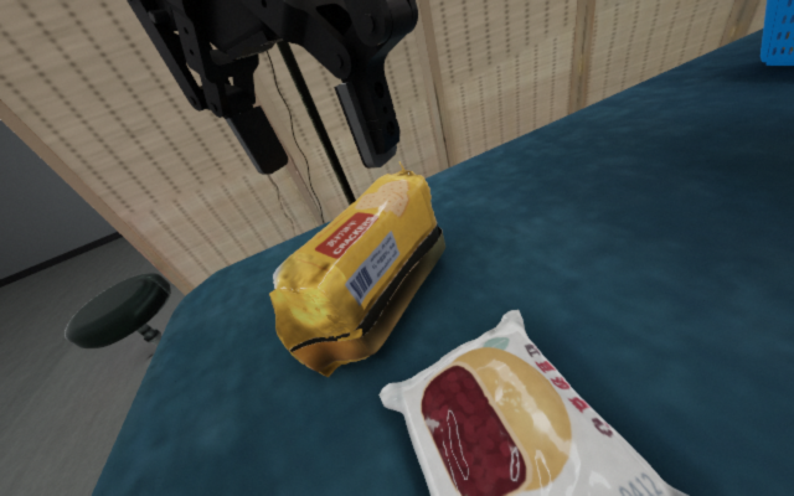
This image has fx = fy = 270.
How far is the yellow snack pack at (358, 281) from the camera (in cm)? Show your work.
Physical size ≈ 13.5 cm
Edge pixels: (285, 346), (434, 215)
Apparent size = √((434 − 285)² + (346 − 215)²) = 198 px
Depth = focal length × physical size / apparent size = 270 × 13.5 / 198 = 18.4 cm
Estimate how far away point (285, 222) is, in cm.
92.7
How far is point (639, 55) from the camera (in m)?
0.936
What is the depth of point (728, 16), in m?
0.899
